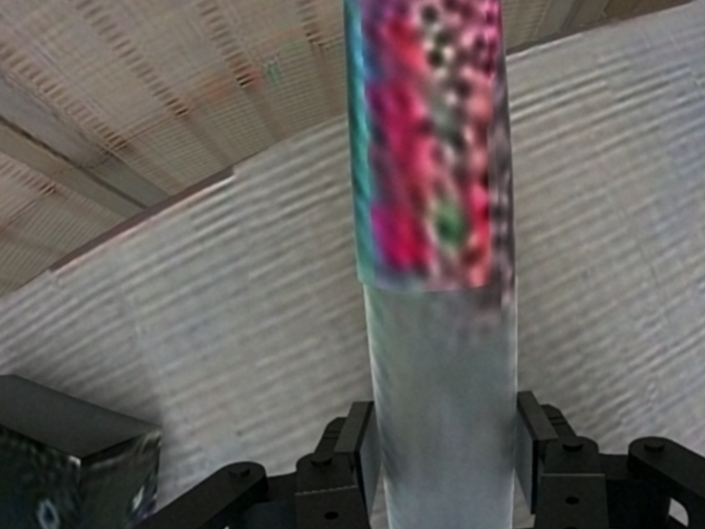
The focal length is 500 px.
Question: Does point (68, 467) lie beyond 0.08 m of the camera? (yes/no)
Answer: Yes.

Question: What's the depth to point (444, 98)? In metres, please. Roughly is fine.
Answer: I'd say 0.10 m.

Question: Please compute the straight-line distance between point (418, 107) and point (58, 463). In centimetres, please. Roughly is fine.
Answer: roughly 18 cm

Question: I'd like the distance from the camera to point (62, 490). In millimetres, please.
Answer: About 163 mm.

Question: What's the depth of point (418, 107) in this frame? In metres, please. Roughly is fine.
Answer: I'd say 0.10 m.

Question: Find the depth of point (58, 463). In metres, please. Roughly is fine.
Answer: About 0.16 m.

